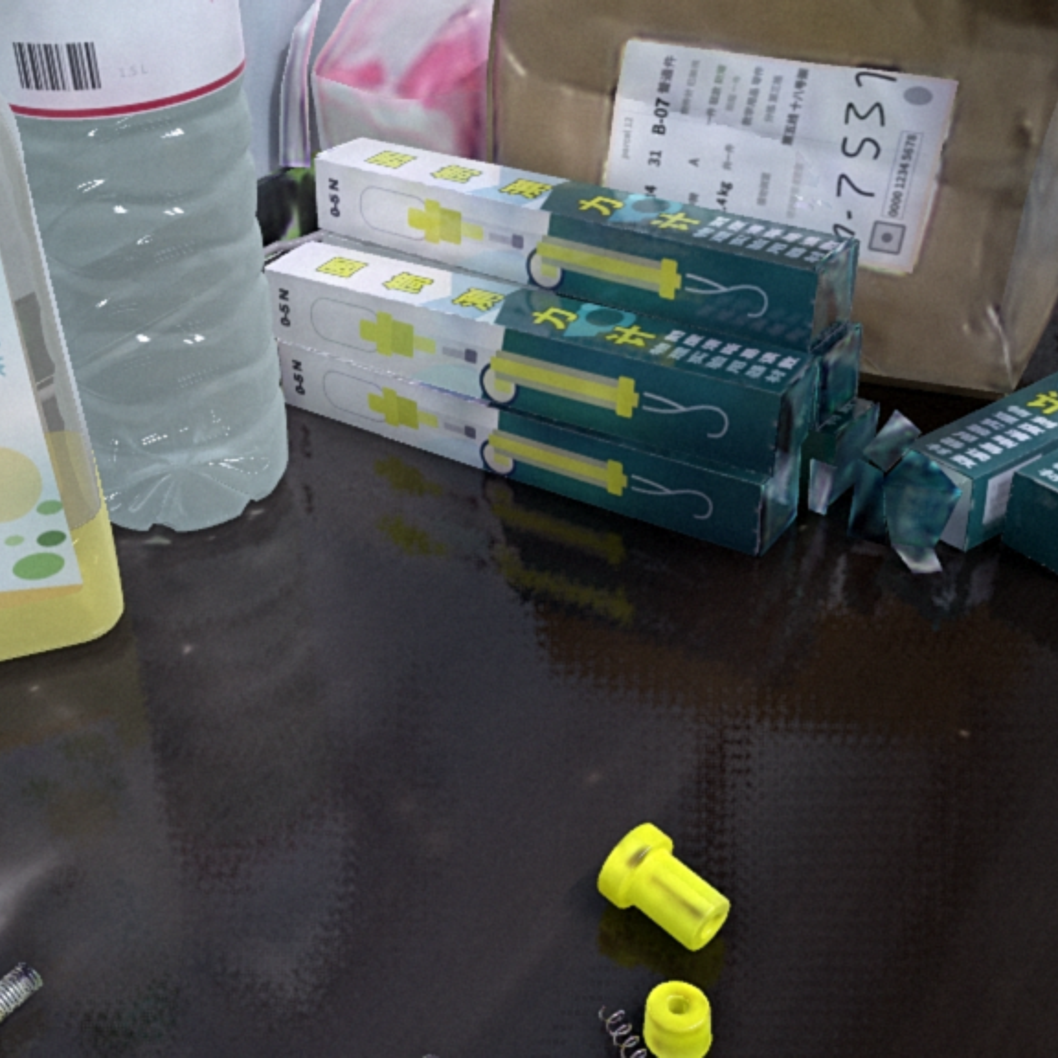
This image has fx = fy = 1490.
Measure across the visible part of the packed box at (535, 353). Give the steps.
True span ≈ 4.7 cm
Edges: (522, 411), (549, 293)
Span in the image = √((549 − 522)² + (411 − 293)²) = 121 px
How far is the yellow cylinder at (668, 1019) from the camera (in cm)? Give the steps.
True span ≈ 1.5 cm
Edges: (644, 1019), (710, 1019)
Span in the image = 710 − 644 = 66 px
Depth = focal length × true span ÷ span in the image = 1490 × 1.5 ÷ 66 = 33.9 cm
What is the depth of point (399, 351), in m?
0.578
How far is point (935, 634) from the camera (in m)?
0.480
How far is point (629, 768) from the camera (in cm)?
43.8
